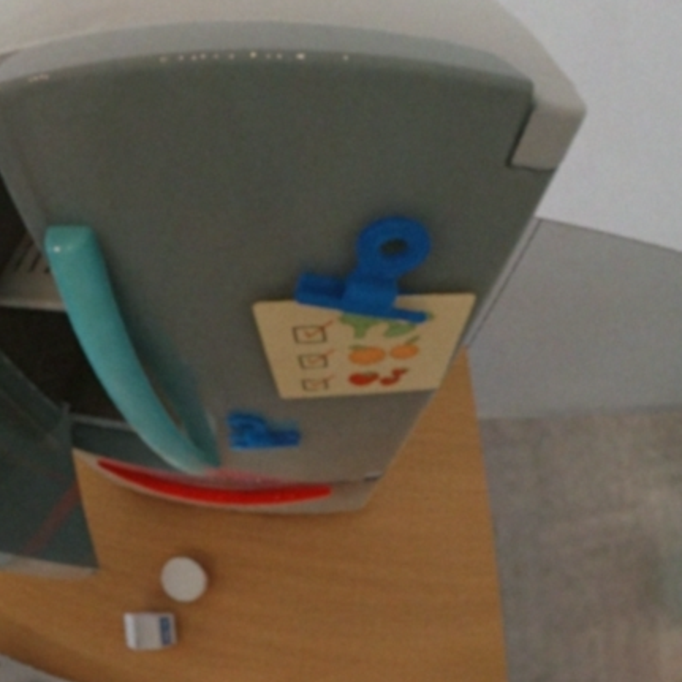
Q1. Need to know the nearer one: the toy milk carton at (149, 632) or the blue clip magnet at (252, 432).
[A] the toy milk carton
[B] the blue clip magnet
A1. B

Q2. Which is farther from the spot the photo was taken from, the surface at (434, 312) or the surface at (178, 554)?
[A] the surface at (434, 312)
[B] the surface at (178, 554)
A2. B

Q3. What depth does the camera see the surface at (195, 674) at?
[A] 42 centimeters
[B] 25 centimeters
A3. A

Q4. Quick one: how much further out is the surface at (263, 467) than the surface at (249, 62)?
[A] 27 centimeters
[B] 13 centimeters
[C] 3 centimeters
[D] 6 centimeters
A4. A

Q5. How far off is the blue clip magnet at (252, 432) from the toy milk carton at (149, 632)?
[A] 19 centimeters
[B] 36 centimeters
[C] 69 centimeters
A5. B

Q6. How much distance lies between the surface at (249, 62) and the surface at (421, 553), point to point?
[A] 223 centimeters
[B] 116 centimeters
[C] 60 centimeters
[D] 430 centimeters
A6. C

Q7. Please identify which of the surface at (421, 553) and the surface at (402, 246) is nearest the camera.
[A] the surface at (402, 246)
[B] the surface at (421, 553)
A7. A

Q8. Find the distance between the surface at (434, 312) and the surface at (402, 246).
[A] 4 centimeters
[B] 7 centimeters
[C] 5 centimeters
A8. A

